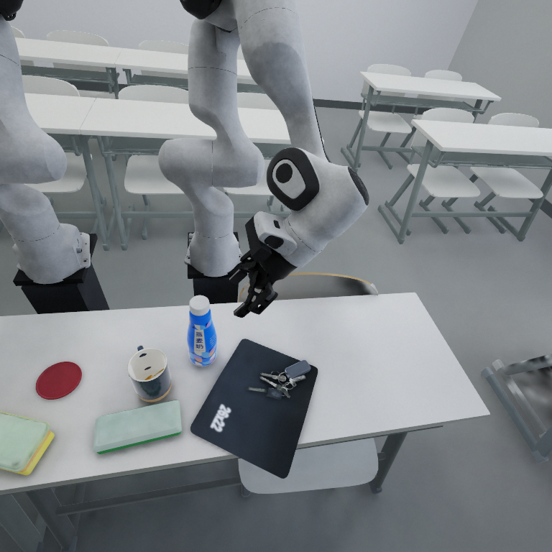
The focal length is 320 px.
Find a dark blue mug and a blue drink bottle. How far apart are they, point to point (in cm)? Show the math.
Dark blue mug: pixel (146, 365), depth ≈ 73.4 cm
Blue drink bottle: pixel (207, 339), depth ≈ 71.5 cm
Difference in the image plane ≈ 15.6 cm
Depth difference = 73.4 - 71.5 = 1.9 cm
Total distance = √(difference in the image plane² + depth difference²) = √(15.6² + 1.9²) = 15.7 cm
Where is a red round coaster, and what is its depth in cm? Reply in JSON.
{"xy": [60, 379], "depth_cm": 72.7}
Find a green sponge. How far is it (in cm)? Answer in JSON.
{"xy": [137, 430], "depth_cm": 64.3}
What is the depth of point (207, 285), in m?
1.013
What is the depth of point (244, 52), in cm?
55.9
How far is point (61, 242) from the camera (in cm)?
87.0
